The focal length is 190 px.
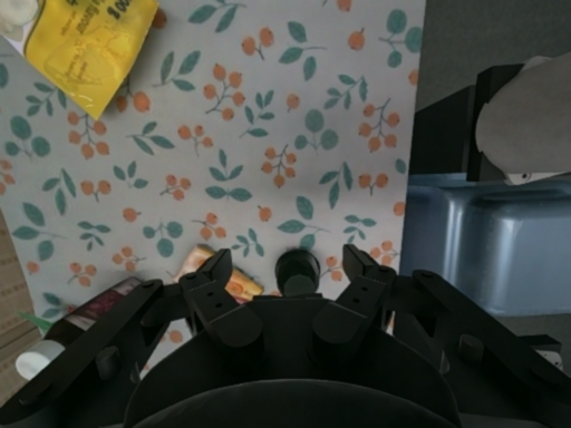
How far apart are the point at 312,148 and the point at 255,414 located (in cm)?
33.1

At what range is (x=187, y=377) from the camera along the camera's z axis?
0.050 meters

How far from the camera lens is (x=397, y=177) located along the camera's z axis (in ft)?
1.074

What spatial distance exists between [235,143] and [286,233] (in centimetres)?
17.9

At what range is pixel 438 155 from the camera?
1.237 feet

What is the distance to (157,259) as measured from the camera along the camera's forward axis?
357 millimetres

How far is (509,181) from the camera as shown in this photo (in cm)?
31.2

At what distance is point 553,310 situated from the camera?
0.349 meters

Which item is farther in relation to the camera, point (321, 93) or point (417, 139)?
point (417, 139)

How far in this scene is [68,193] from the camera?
0.331 metres

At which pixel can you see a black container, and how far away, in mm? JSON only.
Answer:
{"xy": [294, 272], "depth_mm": 290}

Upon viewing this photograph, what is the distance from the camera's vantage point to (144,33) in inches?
10.18

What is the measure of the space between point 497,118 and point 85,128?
642 millimetres

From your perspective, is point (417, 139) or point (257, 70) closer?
point (257, 70)

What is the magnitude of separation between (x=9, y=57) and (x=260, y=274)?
1.726 ft

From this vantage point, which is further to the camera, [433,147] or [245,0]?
[433,147]

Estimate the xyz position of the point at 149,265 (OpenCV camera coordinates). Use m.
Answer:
(-0.258, 0.099, 0.359)

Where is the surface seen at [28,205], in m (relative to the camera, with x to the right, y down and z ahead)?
(-0.455, -0.015, 0.334)
